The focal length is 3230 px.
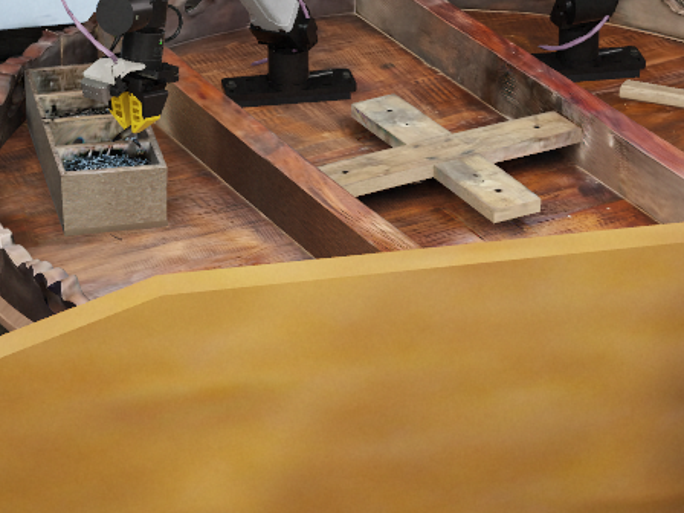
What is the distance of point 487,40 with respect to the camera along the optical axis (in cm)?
486.7

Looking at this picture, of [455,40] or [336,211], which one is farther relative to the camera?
[455,40]

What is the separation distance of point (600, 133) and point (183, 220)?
607mm

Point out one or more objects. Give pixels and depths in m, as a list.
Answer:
- wooden cross brace (431, 151): 4.572 m

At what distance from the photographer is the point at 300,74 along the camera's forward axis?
15.928 ft

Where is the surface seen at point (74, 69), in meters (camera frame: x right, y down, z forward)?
(-0.395, -0.276, 4.766)

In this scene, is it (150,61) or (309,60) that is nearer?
(150,61)

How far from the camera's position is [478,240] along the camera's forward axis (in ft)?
14.62

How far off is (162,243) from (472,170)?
0.45 meters

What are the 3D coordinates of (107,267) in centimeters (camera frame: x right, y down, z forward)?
(-31.9, 1.6, 439.1)

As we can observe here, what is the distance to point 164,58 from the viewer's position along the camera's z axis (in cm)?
480.5

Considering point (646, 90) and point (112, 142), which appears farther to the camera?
point (646, 90)

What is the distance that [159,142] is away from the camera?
4.75 metres

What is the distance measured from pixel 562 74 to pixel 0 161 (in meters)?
0.88

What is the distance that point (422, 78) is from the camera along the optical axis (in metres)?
4.96

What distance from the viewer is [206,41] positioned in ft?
16.68

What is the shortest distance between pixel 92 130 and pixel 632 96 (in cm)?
83.5

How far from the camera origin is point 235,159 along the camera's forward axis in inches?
180.41
